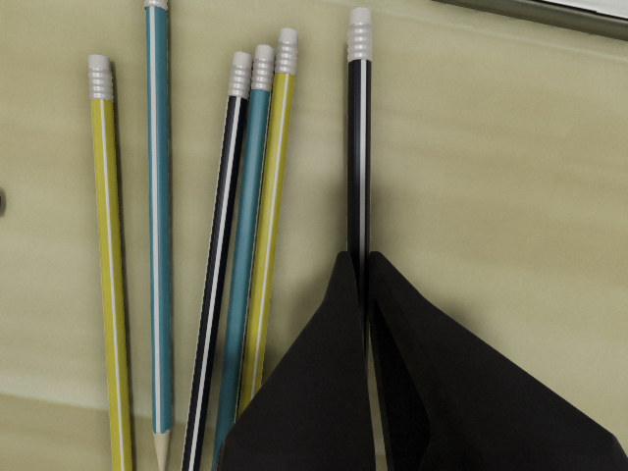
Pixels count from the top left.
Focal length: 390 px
Input: Distance of the yellow pencil at (x=275, y=194) from the lens?
(A) 28.6 cm
(B) 13.7 cm
Output: B
Input: How distant is the teal pencil at (x=163, y=273) from the yellow pencil at (x=275, y=194)?
(A) 12.1 cm
(B) 4.9 cm
(C) 7.7 cm
(D) 18.9 cm
Output: B
Input: Estimate the camera's range to the black pencil at (x=360, y=85).
(A) 19.0 cm
(B) 11.4 cm
(C) 4.1 cm
(D) 6.9 cm
Output: B
Input: i need the depth for the teal pencil at (x=163, y=273)
(A) 14.0 cm
(B) 27.9 cm
Output: A
Input: distance the black pencil at (x=360, y=85) and the spot at pixel (x=90, y=206)
(A) 4.8 cm
(B) 23.3 cm
(C) 10.6 cm
Output: C
Input: What's the camera depth reading for the spot at pixel (x=442, y=89)?
(A) 8.4 cm
(B) 14.0 cm
Output: B
Input: the depth at the spot at pixel (x=214, y=249)?
(A) 7.8 cm
(B) 13.8 cm
Output: B
Input: Find the distance between the spot at pixel (x=326, y=146) and the camera.
(A) 6.5 cm
(B) 14.2 cm
Output: B
